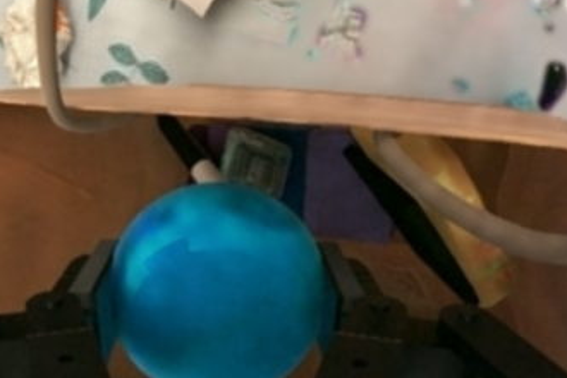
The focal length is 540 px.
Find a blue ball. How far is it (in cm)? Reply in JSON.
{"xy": [207, 329], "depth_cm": 11.4}
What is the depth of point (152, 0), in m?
0.387
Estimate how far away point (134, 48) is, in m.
0.398
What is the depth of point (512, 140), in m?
0.088
